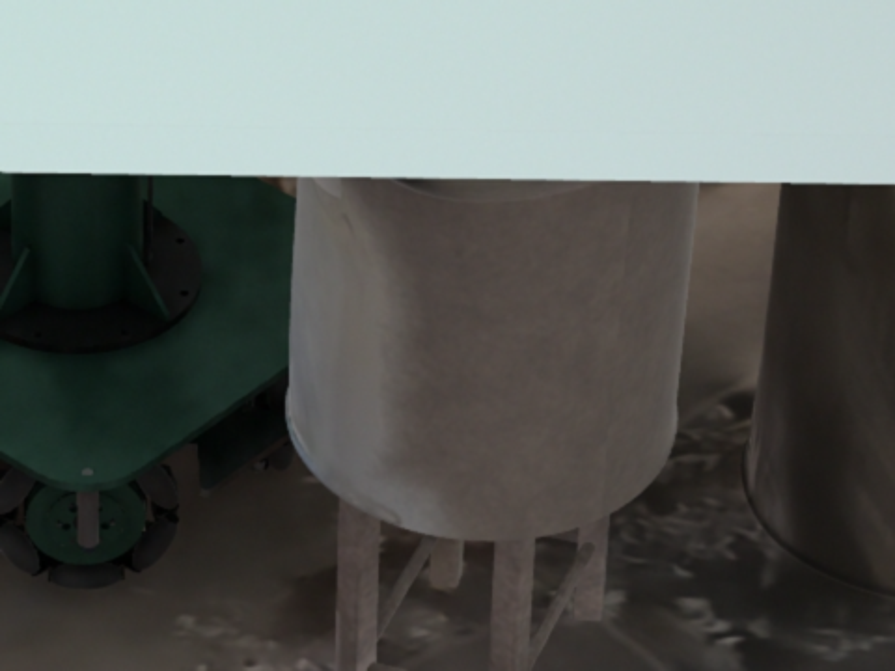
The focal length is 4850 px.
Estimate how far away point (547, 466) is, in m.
4.43
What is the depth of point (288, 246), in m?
4.95
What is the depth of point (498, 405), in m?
4.38
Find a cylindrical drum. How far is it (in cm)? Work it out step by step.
Location: (489, 397)
Edge pixels: (287, 422), (676, 428)
Span in the image = √((676 - 287)² + (428 - 422)²) = 389 px
Real span ≈ 36.4 cm
Distance = focal length × real span / span in the image = 4850 × 36.4 / 389 = 453.8 cm
